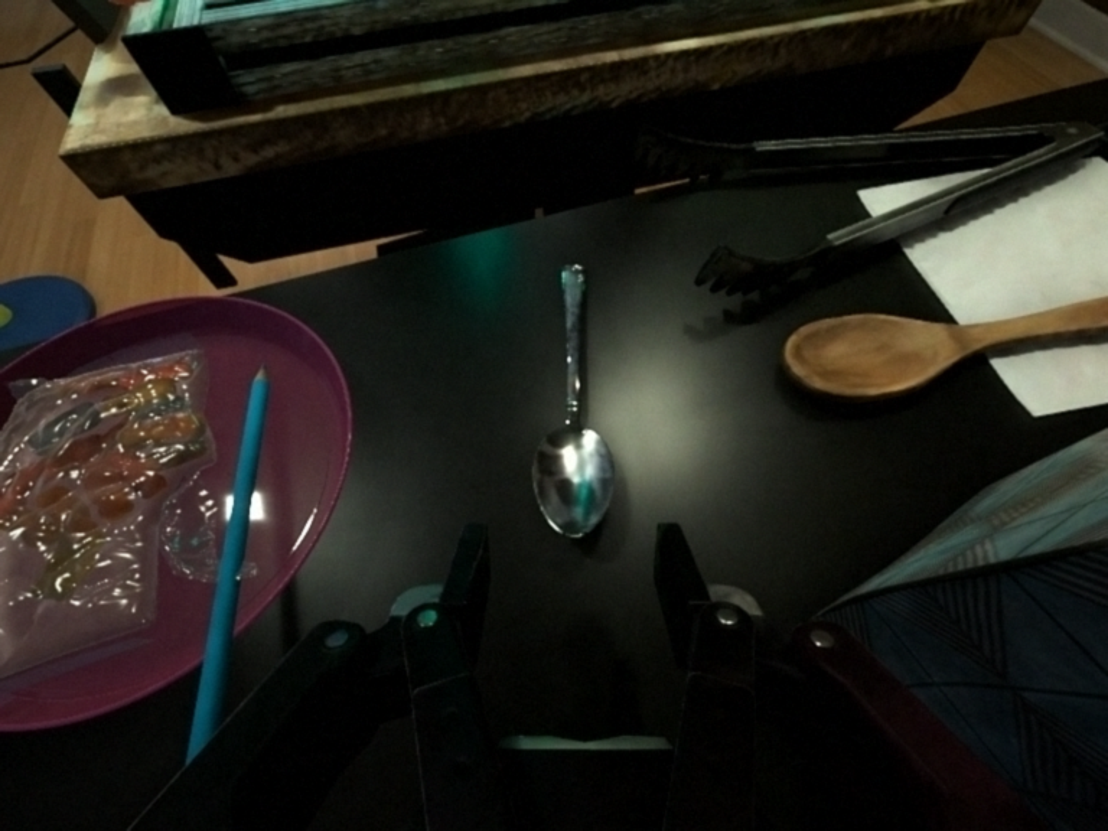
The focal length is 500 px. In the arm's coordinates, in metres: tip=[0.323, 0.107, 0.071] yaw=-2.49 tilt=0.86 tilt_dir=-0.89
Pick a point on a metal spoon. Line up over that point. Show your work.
Metal spoon: pixel (564, 501)
Spot straight below the gripper: (569, 575)
Offset right in the image ≈ -0.001 m
Offset up in the image ≈ 0.028 m
Image right, in the arm's axes = (cos(yaw), sin(yaw)) = (cos(-2.49), sin(-2.49)) = (-0.795, -0.606)
Image up, in the arm's axes = (-sin(yaw), cos(yaw)) = (0.606, -0.795)
Move = offset right × image right + offset up × image up = -0.001 × (-0.795, -0.606) + 0.028 × (0.606, -0.795) = (0.018, -0.022) m
Goal = tip + move = (0.323, 0.107) + (0.018, -0.022) = (0.341, 0.085) m
Length of the move = √(0.018² + (-0.022)²) = 0.028 m
Already lined up (within 0.02 m)? 0.028 ≥ 0.02, so no
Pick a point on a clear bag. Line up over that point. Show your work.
Clear bag: pixel (72, 573)
Spot straight below the gripper: (569, 575)
Offset right in the image ≈ -0.183 m
Offset up in the image ≈ -0.005 m
Image right, in the arm's axes = (cos(yaw), sin(yaw)) = (cos(-2.49), sin(-2.49)) = (-0.795, -0.606)
Image up, in the arm's axes = (-sin(yaw), cos(yaw)) = (0.606, -0.795)
Move = offset right × image right + offset up × image up = -0.183 × (-0.795, -0.606) + (-0.005) × (0.606, -0.795) = (0.142, 0.115) m
Goal = tip + move = (0.323, 0.107) + (0.142, 0.115) = (0.465, 0.222) m
Length of the move = √(0.142² + 0.115²) = 0.183 m
Already lined up (within 0.02 m)? 0.183 ≥ 0.02, so no
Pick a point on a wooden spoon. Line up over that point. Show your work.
Wooden spoon: pixel (856, 342)
Spot straight below the gripper: (569, 575)
Offset right in the image ≈ 0.143 m
Offset up in the image ≈ 0.110 m
Image right, in the arm's axes = (cos(yaw), sin(yaw)) = (cos(-2.49), sin(-2.49)) = (-0.795, -0.606)
Image up, in the arm's axes = (-sin(yaw), cos(yaw)) = (0.606, -0.795)
Move = offset right × image right + offset up × image up = 0.143 × (-0.795, -0.606) + 0.110 × (0.606, -0.795) = (-0.047, -0.174) m
Goal = tip + move = (0.323, 0.107) + (-0.047, -0.174) = (0.276, -0.067) m
Length of the move = √((-0.047)² + (-0.174)²) = 0.180 m
Already lined up (within 0.02 m)? 0.180 ≥ 0.02, so no
